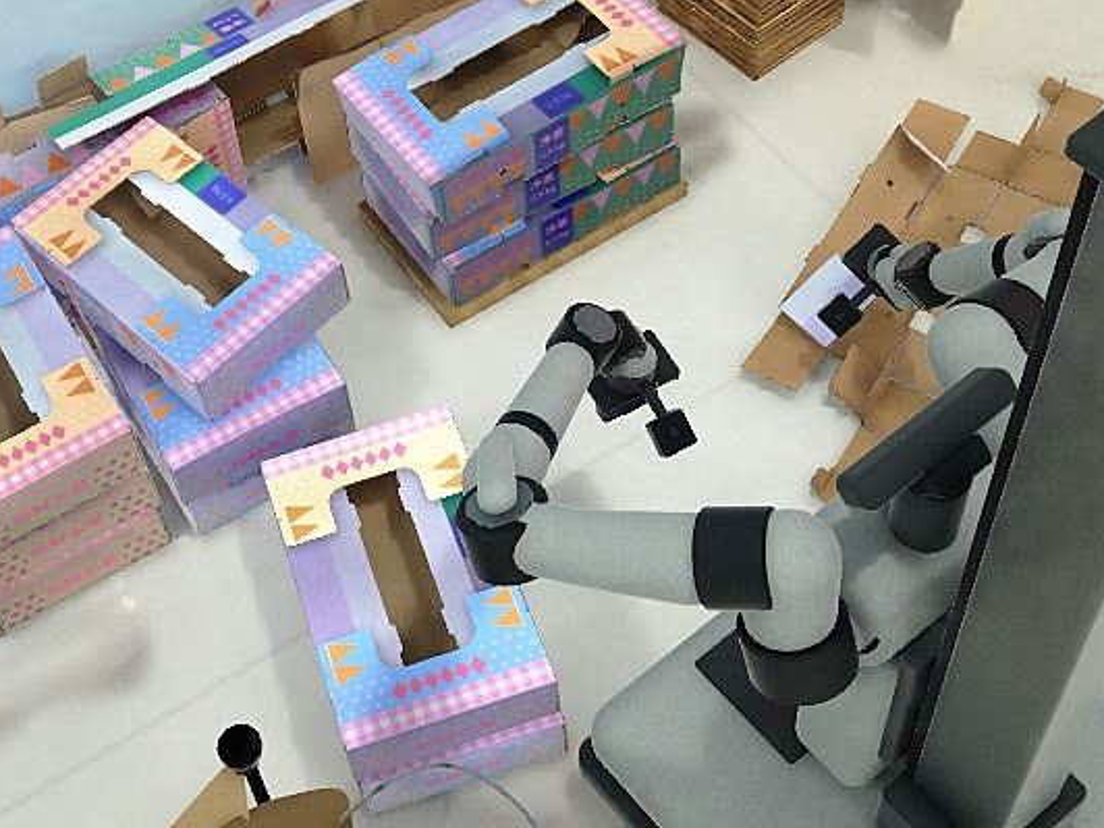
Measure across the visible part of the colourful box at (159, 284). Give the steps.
Real size ≈ 26.3 cm
Opposite edges: (113, 337), (243, 189)
Size in the image = √((243 − 113)² + (337 − 189)²) = 197 px
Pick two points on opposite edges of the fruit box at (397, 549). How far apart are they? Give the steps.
Real size ≈ 40.2 cm
Opposite edges: (360, 432), (460, 744)
Size in the image = √((460 − 360)² + (744 − 432)²) = 328 px
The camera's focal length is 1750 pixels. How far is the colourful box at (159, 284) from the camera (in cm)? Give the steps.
Distance = focal length × real size ÷ size in the image = 1750 × 26.3 ÷ 197 = 233.6 cm
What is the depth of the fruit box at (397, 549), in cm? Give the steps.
Distance = focal length × real size ÷ size in the image = 1750 × 40.2 ÷ 328 = 214.5 cm
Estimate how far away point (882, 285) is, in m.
2.170
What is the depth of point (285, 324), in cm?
223.1
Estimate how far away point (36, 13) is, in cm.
252.9
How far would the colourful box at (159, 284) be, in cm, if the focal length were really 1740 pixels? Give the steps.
Distance = focal length × real size ÷ size in the image = 1740 × 26.3 ÷ 197 = 232.3 cm
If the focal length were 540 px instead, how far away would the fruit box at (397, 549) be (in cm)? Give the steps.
Distance = focal length × real size ÷ size in the image = 540 × 40.2 ÷ 328 = 66.2 cm
